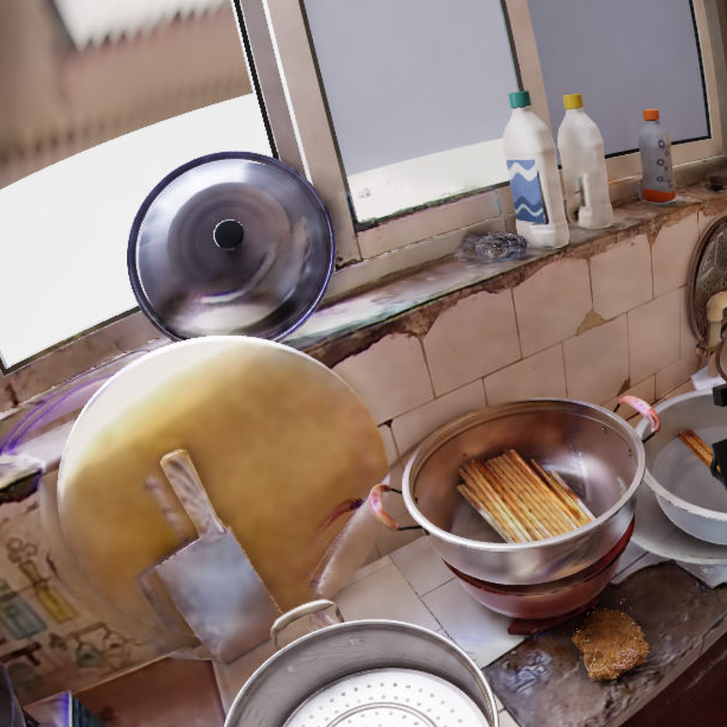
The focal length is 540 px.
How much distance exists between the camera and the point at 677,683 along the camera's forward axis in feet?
3.41

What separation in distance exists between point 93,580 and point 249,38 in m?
0.73

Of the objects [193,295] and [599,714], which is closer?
[599,714]

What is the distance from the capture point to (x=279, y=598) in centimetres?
69.9

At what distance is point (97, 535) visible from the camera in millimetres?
583

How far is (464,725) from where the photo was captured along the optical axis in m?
0.50

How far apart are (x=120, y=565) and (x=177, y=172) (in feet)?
1.67

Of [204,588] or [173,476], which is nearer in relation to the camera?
[173,476]

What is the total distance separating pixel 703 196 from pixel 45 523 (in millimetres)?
1215

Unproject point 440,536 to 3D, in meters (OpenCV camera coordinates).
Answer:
(0.078, 0.181, 0.537)

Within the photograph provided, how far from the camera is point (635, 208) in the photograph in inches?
34.35

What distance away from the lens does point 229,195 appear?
0.65 metres

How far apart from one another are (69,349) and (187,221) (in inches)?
9.59

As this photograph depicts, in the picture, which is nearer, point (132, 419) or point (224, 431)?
point (132, 419)

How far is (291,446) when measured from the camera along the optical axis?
642 mm

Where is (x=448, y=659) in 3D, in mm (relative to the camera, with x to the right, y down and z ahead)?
(87, 332, 534)

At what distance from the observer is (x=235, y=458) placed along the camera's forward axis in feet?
2.04
